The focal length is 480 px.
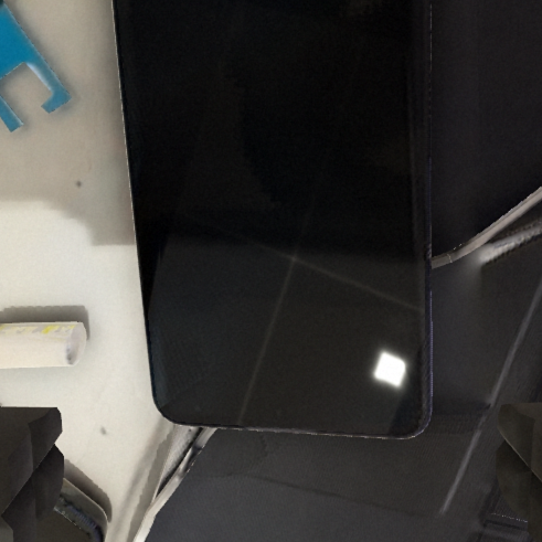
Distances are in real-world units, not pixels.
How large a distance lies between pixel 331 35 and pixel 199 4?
0.03 metres

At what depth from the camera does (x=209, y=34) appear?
114 millimetres

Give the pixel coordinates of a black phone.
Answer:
(331, 131)

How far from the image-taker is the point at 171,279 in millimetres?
130

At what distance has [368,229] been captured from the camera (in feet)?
0.39

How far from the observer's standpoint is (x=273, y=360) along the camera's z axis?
0.13m

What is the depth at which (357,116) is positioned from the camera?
0.11 m

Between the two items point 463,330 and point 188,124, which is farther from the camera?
point 463,330

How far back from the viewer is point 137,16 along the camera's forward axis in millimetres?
114

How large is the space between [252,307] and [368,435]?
46 millimetres

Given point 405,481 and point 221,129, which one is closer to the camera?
point 221,129

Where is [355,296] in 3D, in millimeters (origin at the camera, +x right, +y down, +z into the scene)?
(22, 6, 125)

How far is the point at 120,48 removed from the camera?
11.7cm

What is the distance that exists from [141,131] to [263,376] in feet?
0.24

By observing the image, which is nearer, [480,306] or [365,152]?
[365,152]

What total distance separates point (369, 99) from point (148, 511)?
0.13 metres

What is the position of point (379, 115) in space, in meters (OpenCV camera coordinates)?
(0.026, -0.038, 0.113)

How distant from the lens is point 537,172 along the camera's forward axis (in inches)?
5.30
